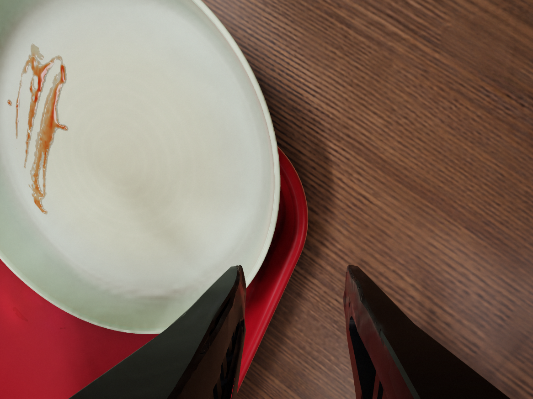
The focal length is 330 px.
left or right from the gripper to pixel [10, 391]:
Left
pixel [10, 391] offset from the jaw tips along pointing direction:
0.052 meters
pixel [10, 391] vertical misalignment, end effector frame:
Down 0.160 meters
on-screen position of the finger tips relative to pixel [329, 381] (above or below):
Above
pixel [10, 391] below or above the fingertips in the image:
Below
